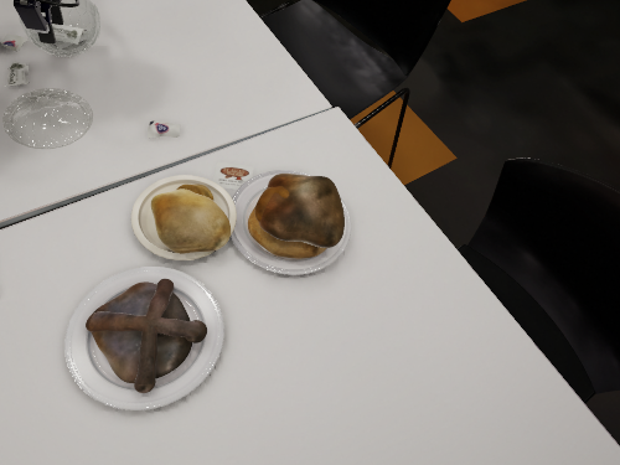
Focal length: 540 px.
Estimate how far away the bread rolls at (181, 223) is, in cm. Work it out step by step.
Physical size ~ 9.3 cm
Edges: (156, 229), (225, 213)
Size in the image = sqrt((225 - 156)**2 + (229 - 213)**2) = 71 px
Distance = focal length * physical size / size in the image = 540 * 9.3 / 71 = 70.7 cm
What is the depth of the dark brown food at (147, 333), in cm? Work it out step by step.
Physical size ~ 12.2 cm
Edges: (117, 295), (175, 368)
Size in the image = sqrt((175 - 117)**2 + (368 - 295)**2) = 93 px
Distance = focal length * physical size / size in the image = 540 * 12.2 / 93 = 70.8 cm
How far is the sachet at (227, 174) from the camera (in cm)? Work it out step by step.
Physical size ~ 5.8 cm
Edges: (214, 173), (251, 178)
Size in the image = sqrt((251 - 214)**2 + (178 - 173)**2) = 37 px
Distance = focal length * physical size / size in the image = 540 * 5.8 / 37 = 84.6 cm
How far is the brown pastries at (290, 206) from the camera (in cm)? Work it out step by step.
Physical size ~ 12.4 cm
Edges: (258, 200), (344, 216)
Size in the image = sqrt((344 - 258)**2 + (216 - 200)**2) = 87 px
Distance = focal length * physical size / size in the image = 540 * 12.4 / 87 = 77.0 cm
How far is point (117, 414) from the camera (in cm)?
63.6
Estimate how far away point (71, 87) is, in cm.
89.3
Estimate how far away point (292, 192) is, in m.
0.75
